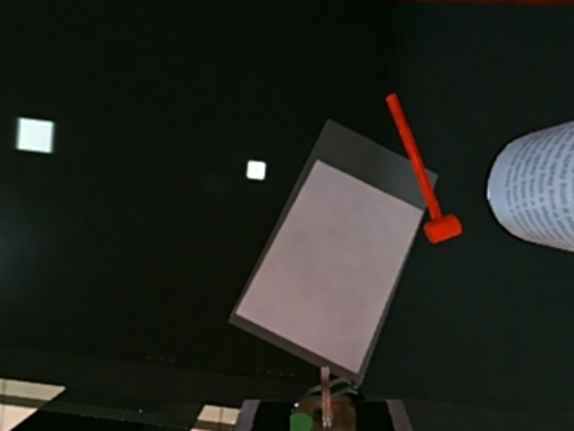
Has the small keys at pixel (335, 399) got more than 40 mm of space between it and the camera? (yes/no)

Yes.

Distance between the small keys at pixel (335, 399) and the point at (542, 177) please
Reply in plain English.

The distance is about 97 mm.

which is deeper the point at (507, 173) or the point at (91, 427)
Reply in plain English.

The point at (91, 427) is farther.

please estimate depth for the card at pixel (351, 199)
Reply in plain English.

112 mm.

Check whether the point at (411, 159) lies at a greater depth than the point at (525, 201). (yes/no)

Yes.

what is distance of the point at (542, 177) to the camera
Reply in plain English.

Maybe 73 mm.

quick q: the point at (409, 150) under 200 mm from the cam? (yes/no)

Yes.

